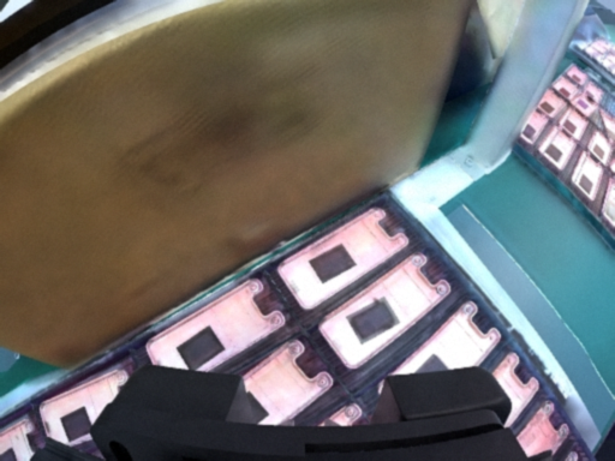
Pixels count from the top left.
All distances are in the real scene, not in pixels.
Distance between point 66,412 and point 293,394 please
Answer:
190 millimeters.
I'd like the distance from the camera to point 366,192.
Answer:
284 millimeters.
delta depth point 240,244 vs point 155,85?
Answer:
123 millimeters.
